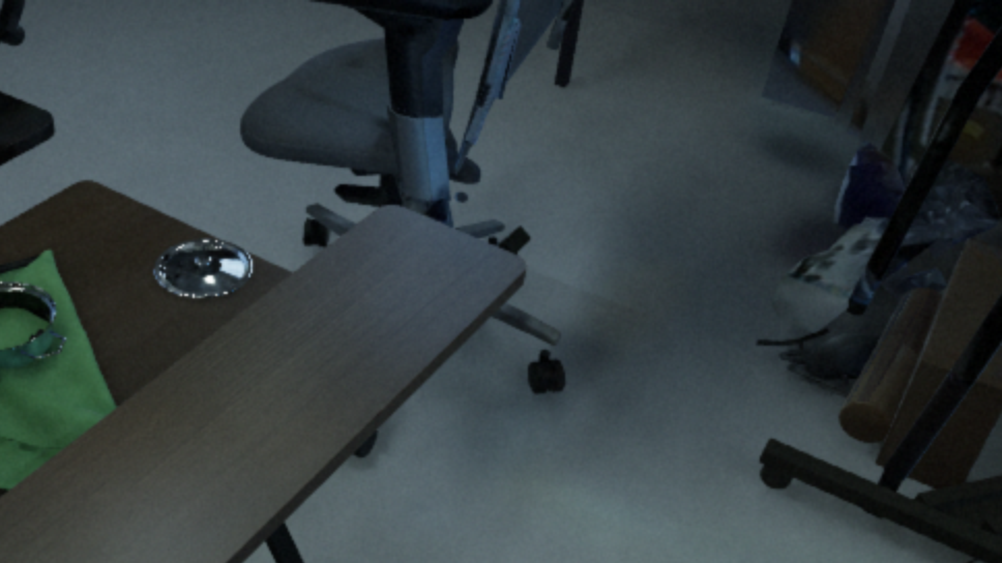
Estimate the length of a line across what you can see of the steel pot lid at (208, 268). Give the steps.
Real size: about 9.7 cm
Opposite edges: (155, 268), (252, 268)
Size in pixels = 252 - 155 = 97 px
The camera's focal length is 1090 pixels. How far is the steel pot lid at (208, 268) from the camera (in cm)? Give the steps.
Depth = focal length * real size / size in pixels = 1090 * 9.7 / 97 = 109.0 cm
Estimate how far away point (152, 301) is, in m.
1.051
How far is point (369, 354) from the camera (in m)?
0.807
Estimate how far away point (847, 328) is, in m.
2.167
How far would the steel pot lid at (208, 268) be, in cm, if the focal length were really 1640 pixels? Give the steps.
Depth = focal length * real size / size in pixels = 1640 * 9.7 / 97 = 164.0 cm
